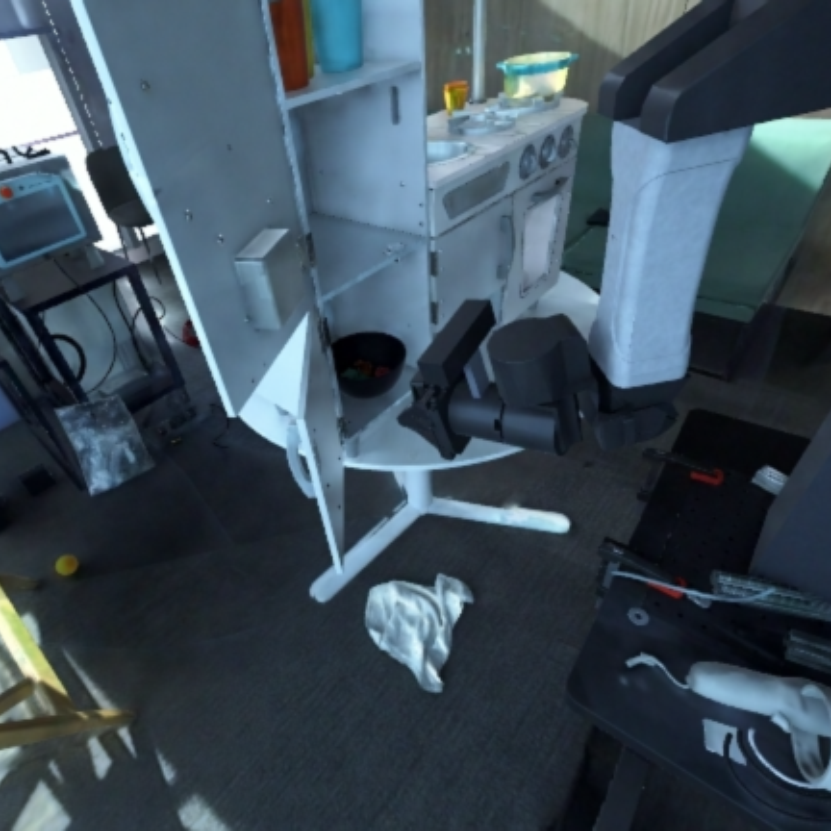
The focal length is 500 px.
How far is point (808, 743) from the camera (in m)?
0.50
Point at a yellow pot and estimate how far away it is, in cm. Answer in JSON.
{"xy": [522, 72], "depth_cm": 98.2}
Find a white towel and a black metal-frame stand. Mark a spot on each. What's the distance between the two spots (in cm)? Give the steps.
White towel: pixel (406, 606), depth ≈ 146.3 cm
Black metal-frame stand: pixel (91, 343), depth ≈ 214.4 cm
Offset in the image plane ≈ 155.1 cm
Depth offset = 214.4 − 146.3 = 68.1 cm
Straight-line distance = √(offset in the image plane² + depth offset²) = √(155.1² + 68.1²) = 169.4 cm
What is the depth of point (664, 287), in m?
0.34
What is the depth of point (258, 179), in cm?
52.8
